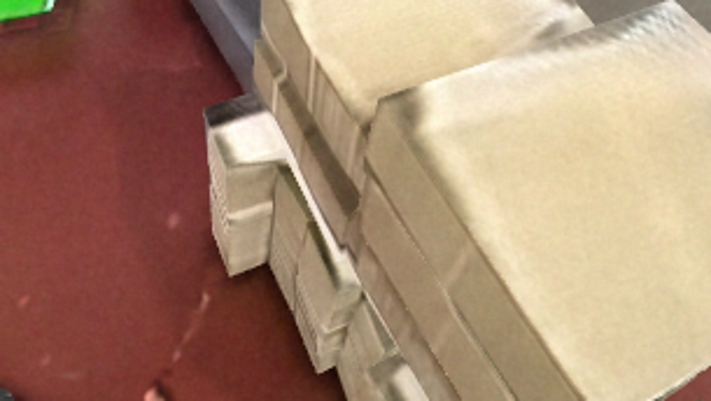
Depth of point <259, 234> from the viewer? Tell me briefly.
Approximately 14.2 inches.
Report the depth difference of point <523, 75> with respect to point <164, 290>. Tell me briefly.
Approximately -6.4 inches.
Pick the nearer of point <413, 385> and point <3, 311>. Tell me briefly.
Point <413, 385>, by the look of it.
